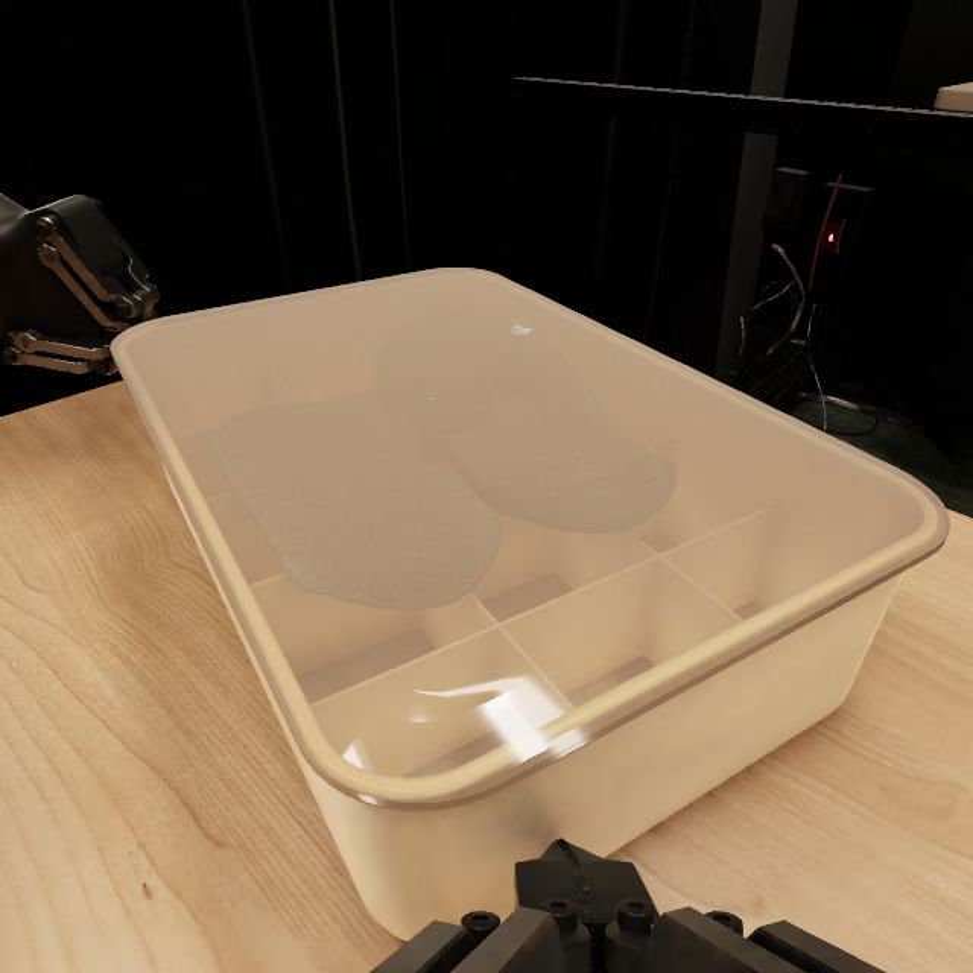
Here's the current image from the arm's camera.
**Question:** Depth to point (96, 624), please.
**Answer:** Roughly 29.3 cm.

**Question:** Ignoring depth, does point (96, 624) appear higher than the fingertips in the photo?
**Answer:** Yes.

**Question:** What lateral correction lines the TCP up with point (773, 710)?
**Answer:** Right 6.6 cm.

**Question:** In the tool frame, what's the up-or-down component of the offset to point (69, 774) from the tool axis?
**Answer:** Up 0.6 cm.

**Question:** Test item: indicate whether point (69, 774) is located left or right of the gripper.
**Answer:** Left.

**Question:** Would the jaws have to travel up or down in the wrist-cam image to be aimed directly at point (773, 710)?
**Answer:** Up.

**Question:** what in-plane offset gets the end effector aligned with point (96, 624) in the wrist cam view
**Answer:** Left 17.1 cm; up 4.9 cm.

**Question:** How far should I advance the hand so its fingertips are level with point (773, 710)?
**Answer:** Roughly 2.8 cm.

